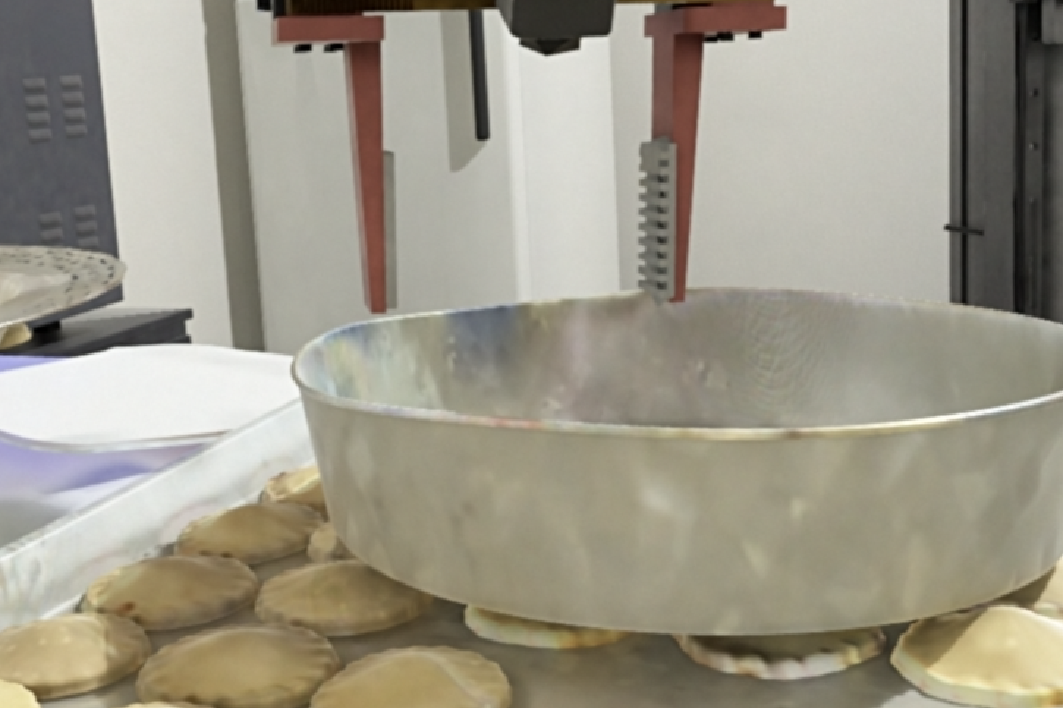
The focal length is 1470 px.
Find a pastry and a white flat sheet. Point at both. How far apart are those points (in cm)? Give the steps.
Pastry: at (225, 582), depth ≈ 47.7 cm
White flat sheet: at (134, 403), depth ≈ 75.9 cm
Difference across the image ≈ 7.8 cm
Depth difference = 75.9 - 47.7 = 28.2 cm
Straight-line distance = √(difference across the image² + depth difference²) = √(7.8² + 28.2²) = 29.3 cm
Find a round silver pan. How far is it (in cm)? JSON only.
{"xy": [851, 417], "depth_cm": 56.4}
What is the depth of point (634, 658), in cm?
40.9
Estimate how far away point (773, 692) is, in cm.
38.1
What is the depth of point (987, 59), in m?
1.116
